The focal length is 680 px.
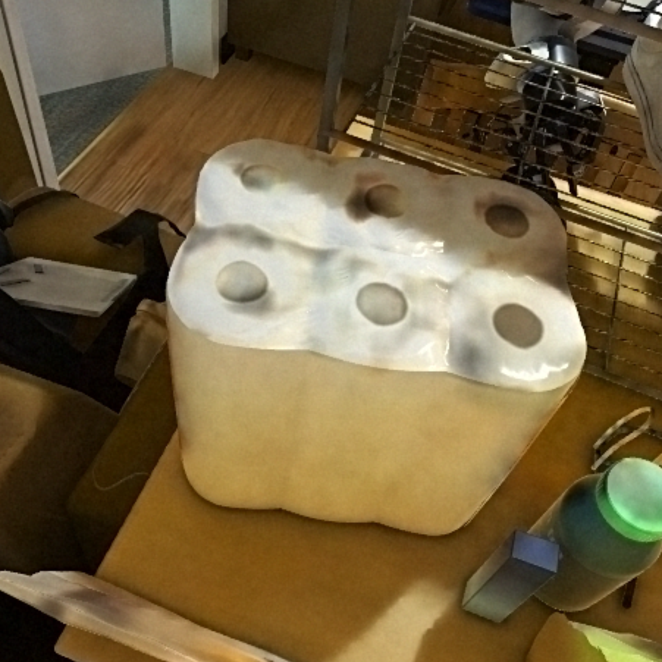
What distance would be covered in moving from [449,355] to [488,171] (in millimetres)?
678

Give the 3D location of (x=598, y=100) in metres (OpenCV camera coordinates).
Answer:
(0.395, -0.341, 1.006)

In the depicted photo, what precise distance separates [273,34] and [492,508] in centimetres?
205.1

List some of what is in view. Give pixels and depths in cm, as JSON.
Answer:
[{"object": "shoe rack", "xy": [655, 34], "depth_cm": 54.6}, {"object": "flat packet", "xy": [107, 602], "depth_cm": 52.5}, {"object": "paper towel roll pack", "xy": [339, 275], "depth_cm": 51.2}, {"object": "green lidded jar", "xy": [598, 554], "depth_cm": 56.8}]

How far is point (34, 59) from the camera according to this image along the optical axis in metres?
2.120

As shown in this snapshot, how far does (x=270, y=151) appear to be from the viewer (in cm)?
58.1

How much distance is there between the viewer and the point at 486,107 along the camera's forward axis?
1.111 metres

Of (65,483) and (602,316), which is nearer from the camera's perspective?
(65,483)

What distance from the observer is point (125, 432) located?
2.686 feet

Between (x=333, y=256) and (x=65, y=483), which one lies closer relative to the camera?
(x=333, y=256)

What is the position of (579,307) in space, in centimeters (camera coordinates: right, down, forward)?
(33.7, -3.2, 92.9)

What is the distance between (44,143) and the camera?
160.2cm

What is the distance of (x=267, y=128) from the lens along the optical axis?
2.280 metres

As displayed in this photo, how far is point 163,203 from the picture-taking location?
2003mm

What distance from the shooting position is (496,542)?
71.1cm

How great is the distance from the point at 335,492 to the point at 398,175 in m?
0.294

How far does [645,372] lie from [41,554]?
0.753 metres

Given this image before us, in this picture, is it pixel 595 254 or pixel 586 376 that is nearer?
pixel 586 376
